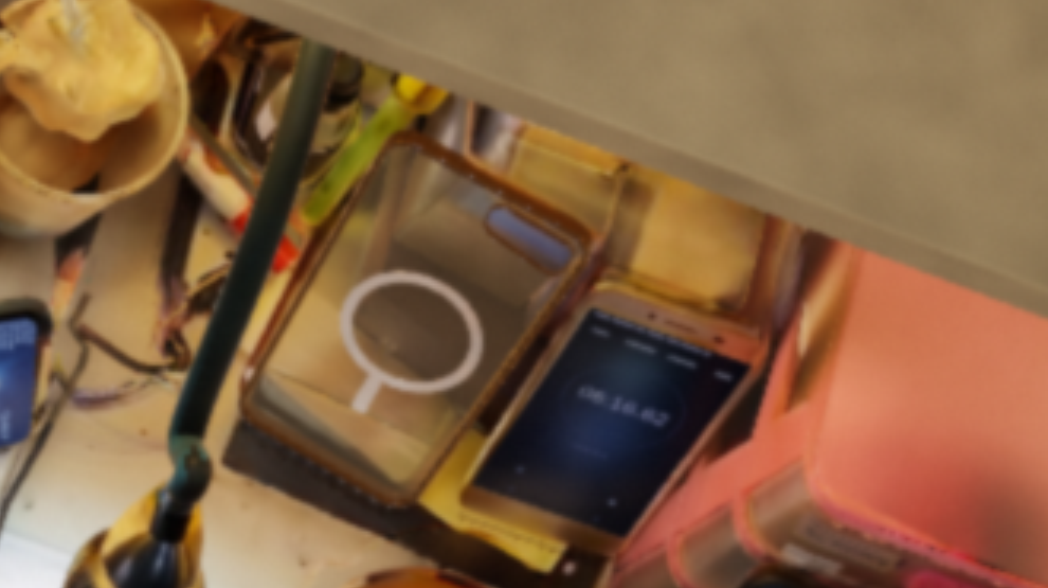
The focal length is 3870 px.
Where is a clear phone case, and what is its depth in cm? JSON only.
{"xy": [376, 303], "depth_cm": 145.3}
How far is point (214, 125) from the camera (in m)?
1.540
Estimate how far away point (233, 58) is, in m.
1.552
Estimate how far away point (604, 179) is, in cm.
142.8
